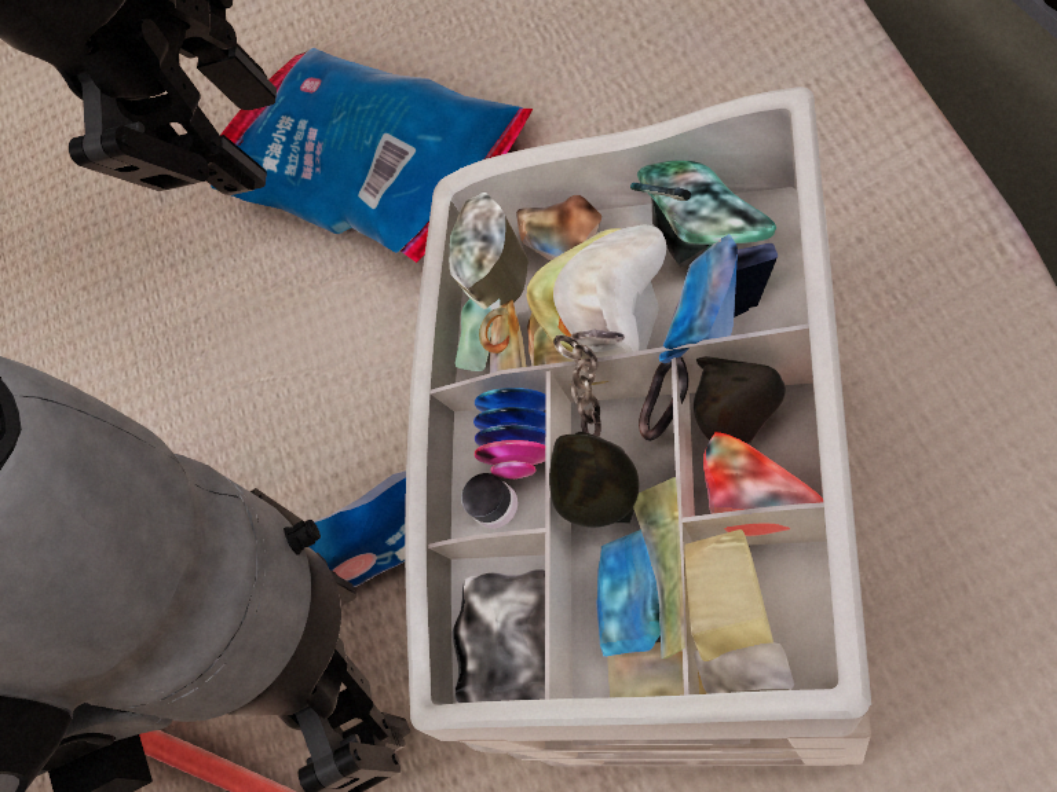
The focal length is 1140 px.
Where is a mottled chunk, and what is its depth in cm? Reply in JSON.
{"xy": [487, 230], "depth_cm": 43.0}
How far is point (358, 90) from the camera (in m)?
0.694
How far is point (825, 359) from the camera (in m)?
0.359
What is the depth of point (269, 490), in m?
0.670
